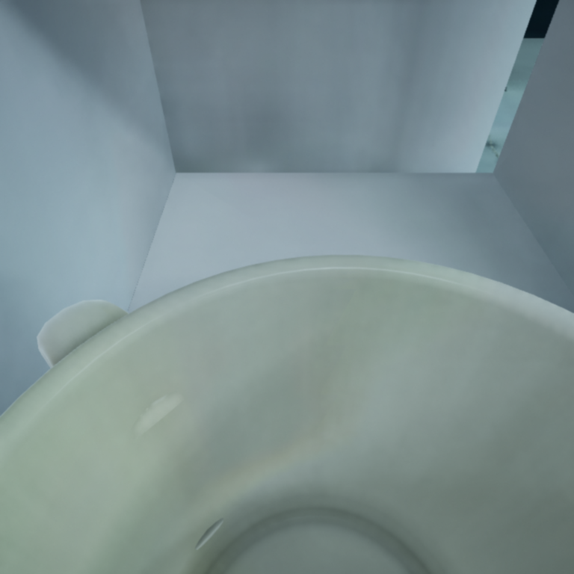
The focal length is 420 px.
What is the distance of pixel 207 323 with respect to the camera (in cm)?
5.9

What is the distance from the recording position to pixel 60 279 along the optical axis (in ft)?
0.542

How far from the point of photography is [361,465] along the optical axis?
102 mm

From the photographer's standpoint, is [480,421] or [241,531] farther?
[241,531]

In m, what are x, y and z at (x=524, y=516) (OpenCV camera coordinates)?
(0.041, 0.039, 0.073)

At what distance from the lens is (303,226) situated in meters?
0.289

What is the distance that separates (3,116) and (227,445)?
12.4 centimetres

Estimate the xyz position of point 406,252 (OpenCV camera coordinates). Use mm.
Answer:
(76, -22, 269)

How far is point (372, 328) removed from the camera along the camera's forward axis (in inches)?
2.66

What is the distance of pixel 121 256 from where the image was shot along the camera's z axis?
22.7 cm

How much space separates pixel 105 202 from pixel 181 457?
0.165 meters

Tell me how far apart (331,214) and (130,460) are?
0.254m

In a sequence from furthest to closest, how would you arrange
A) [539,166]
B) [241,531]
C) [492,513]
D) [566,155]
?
[539,166]
[566,155]
[241,531]
[492,513]

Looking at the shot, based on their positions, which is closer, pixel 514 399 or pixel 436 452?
pixel 514 399

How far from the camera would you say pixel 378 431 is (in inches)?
3.51

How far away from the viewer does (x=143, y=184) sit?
10.32 inches

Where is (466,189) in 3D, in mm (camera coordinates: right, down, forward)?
(136, -74, 321)

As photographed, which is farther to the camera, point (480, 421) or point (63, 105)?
point (63, 105)

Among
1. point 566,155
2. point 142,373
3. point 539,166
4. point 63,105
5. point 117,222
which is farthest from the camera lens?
point 539,166

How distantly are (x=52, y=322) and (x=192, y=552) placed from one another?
0.069 meters

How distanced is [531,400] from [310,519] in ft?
0.265

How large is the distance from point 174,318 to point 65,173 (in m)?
0.145

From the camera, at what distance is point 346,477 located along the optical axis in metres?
0.109
